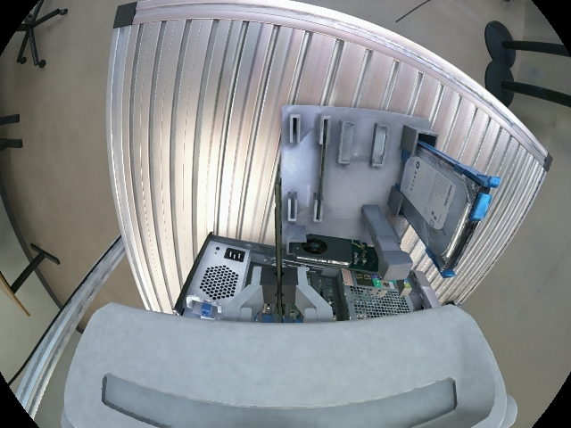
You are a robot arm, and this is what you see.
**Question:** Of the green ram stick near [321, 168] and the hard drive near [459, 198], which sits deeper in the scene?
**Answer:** the green ram stick

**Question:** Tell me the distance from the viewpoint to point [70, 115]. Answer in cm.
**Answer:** 80.3 centimeters

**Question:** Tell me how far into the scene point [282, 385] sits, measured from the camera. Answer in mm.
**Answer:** 64 millimeters

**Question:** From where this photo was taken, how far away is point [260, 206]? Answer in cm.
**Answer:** 34.2 centimeters

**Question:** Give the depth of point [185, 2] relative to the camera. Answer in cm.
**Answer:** 18.1 centimeters

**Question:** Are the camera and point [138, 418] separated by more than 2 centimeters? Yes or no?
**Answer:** yes

